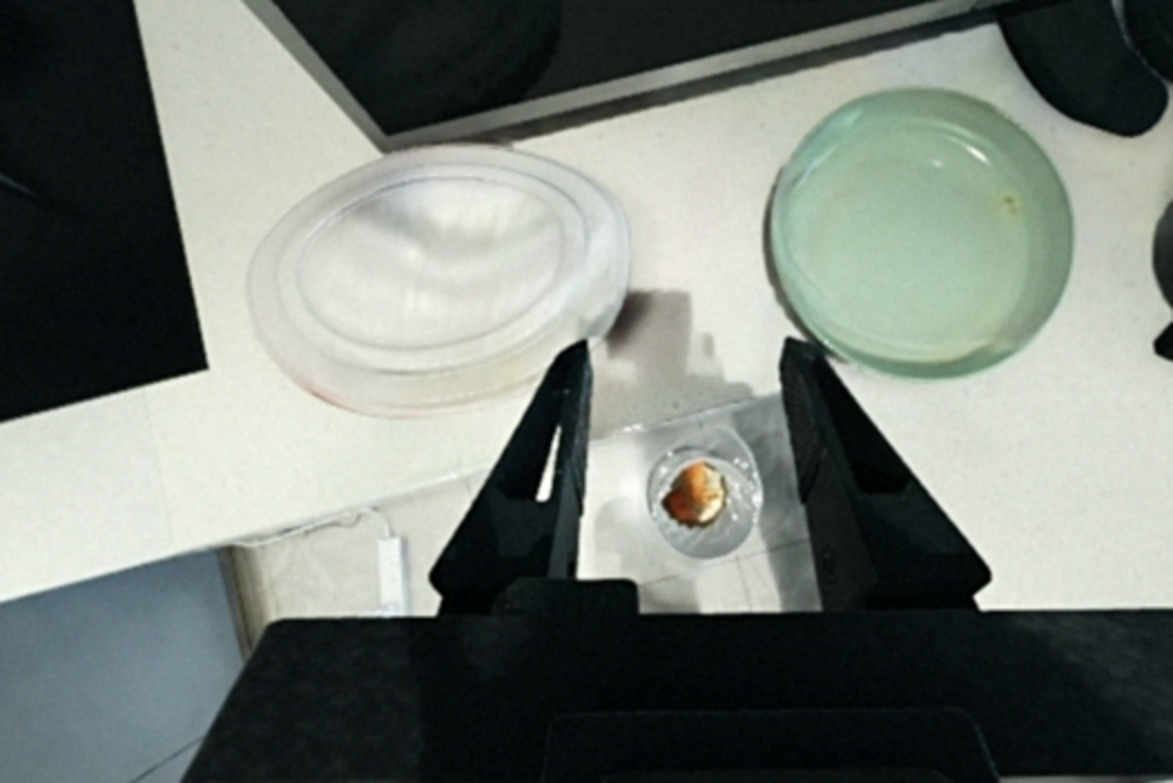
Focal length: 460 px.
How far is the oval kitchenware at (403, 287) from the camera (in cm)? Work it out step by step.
Real size ≈ 23.6 cm
Edge pixels: (250, 318), (630, 242)
Size in pixels = √((630 - 250)² + (318 - 242)²) = 388 px
Depth = focal length × real size / size in pixels = 460 × 23.6 / 388 = 28.0 cm
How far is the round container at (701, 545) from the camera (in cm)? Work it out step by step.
Real size ≈ 24.1 cm
Edge pixels: (678, 441), (719, 564)
Size in pixels = √((719 - 678)² + (564 - 441)²) = 130 px
Depth = focal length × real size / size in pixels = 460 × 24.1 / 130 = 85.3 cm
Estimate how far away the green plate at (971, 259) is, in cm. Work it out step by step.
Real size ≈ 20.1 cm
Edge pixels: (771, 234), (1077, 234)
Size in pixels = 1077 - 771 = 306 px
Depth = focal length × real size / size in pixels = 460 × 20.1 / 306 = 30.2 cm
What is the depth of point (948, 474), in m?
0.325
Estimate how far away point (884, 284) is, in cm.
32.9
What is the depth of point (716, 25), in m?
0.272
